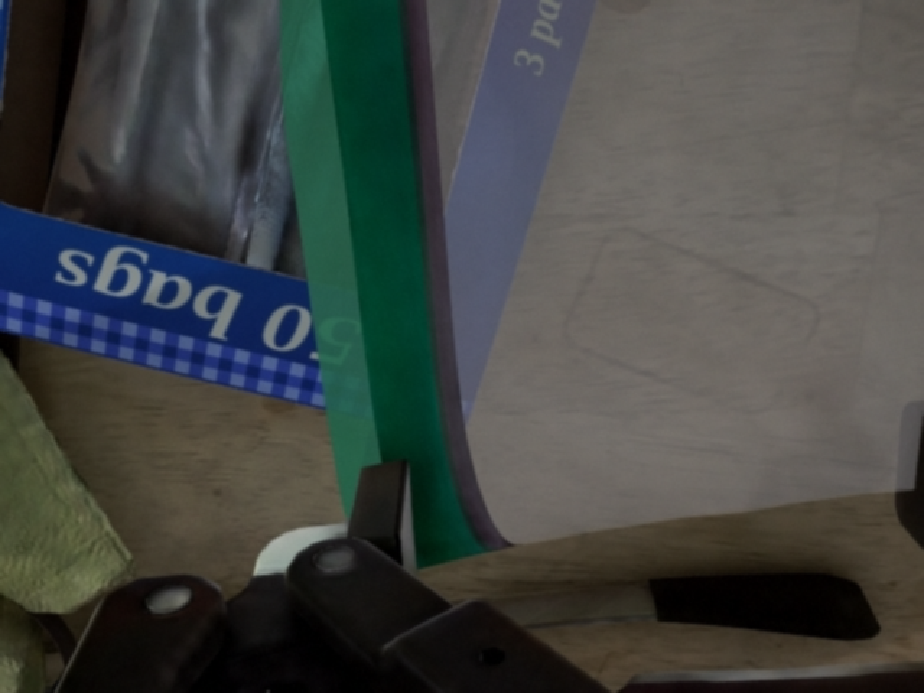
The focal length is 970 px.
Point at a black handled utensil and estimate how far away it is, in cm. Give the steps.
Position in the image: (768, 596)
Endpoints: (498, 596), (871, 608)
Apparent size = √((871 − 498)² + (608 − 596)²) = 373 px
Real size ≈ 12.1 cm
Distance from the camera = focal length × real size ÷ apparent size = 970 × 12.1 ÷ 373 = 31.5 cm
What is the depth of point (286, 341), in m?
0.209
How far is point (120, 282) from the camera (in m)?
0.204
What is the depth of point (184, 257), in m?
0.202
